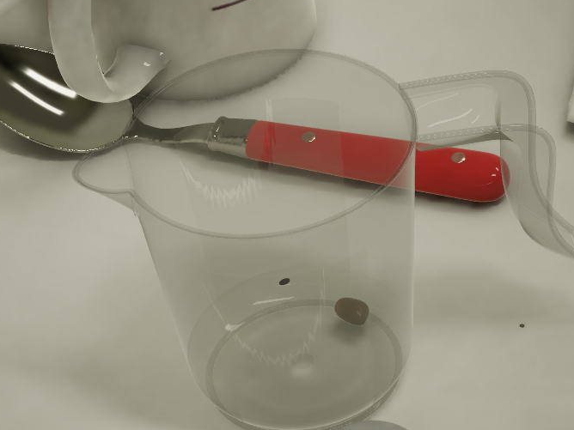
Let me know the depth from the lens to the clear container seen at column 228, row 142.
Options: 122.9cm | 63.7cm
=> 63.7cm
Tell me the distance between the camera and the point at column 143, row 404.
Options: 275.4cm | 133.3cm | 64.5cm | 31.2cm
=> 64.5cm
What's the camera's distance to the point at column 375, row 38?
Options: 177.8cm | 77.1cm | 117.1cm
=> 77.1cm
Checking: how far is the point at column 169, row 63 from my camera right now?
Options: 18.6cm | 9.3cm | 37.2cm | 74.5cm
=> 74.5cm
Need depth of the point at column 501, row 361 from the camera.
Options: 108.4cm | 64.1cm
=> 64.1cm
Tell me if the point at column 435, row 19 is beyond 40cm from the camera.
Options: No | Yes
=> Yes
